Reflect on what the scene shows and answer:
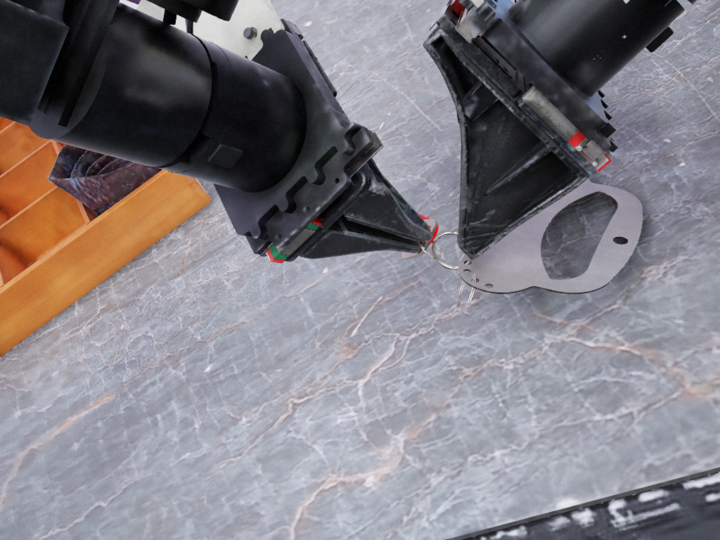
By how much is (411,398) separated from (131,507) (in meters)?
0.193

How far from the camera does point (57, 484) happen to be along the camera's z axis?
1.796ft

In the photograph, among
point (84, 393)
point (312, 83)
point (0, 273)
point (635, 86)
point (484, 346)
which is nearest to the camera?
point (312, 83)

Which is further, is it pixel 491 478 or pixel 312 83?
pixel 491 478

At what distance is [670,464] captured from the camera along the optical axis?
38.6cm

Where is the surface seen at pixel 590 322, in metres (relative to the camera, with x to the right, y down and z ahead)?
(0.130, 0.030, 0.453)

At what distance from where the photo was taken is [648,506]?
375 mm

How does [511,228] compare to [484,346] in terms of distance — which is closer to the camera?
[511,228]

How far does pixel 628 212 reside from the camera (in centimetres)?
47.7

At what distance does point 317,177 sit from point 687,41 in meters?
0.346

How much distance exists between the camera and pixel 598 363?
435mm

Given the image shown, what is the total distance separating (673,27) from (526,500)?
1.196 feet

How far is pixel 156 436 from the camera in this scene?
0.537 meters

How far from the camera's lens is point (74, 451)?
560mm

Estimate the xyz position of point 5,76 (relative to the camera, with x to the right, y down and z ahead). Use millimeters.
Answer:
(-112, -61, 254)

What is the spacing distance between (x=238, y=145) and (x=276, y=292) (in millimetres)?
252

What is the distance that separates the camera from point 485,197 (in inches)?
16.29

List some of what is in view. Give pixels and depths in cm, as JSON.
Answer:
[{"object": "flat metal plate", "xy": [511, 265], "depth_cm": 43.6}]
